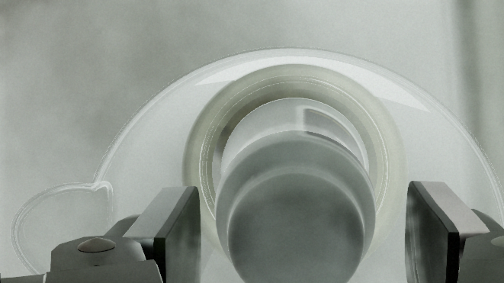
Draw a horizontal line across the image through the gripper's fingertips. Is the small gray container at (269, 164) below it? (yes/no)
no
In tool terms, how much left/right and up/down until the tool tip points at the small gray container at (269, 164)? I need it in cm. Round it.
left: 1 cm, up: 1 cm
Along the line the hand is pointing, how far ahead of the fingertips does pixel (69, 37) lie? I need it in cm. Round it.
roughly 7 cm
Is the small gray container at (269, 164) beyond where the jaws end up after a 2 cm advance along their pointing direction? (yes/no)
no
